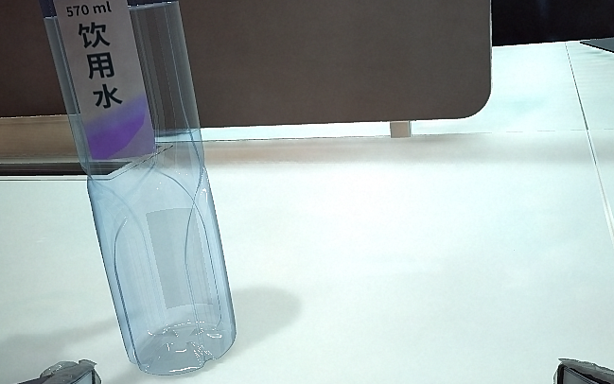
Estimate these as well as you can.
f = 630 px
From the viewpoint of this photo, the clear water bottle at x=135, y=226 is 30.3 cm away.
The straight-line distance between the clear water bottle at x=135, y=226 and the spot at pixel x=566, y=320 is 23.1 cm.
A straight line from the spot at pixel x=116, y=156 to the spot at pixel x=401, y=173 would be 36.8 cm long.
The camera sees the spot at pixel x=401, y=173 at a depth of 61.4 cm.
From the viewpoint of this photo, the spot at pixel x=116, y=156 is 29.2 cm away.
